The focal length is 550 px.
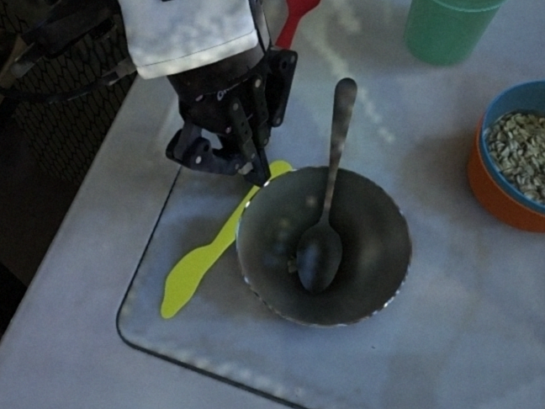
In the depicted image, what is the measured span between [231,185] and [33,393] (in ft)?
0.763

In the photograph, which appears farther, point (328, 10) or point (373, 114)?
point (328, 10)

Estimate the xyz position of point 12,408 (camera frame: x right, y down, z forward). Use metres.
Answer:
(-0.196, 0.154, 0.393)

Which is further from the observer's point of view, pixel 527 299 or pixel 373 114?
pixel 373 114

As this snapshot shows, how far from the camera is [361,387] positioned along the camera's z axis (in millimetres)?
413

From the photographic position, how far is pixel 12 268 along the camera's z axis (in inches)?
54.59

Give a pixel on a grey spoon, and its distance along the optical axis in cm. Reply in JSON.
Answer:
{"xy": [318, 260], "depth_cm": 44.6}

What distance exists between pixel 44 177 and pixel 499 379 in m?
1.380

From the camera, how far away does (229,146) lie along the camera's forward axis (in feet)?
1.431

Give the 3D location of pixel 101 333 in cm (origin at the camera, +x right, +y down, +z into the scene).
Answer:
(-13.5, 10.2, 42.3)

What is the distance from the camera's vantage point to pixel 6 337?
1.375ft

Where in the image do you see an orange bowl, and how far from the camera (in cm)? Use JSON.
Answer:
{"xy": [532, 220], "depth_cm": 43.8}

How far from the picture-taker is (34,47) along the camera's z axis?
348 mm

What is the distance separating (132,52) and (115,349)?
24.4 centimetres

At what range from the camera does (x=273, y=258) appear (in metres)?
0.443

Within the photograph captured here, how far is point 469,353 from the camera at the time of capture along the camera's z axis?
16.78 inches

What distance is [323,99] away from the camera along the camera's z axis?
527 mm

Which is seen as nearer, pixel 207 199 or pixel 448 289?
pixel 448 289

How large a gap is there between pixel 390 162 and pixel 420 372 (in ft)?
0.586
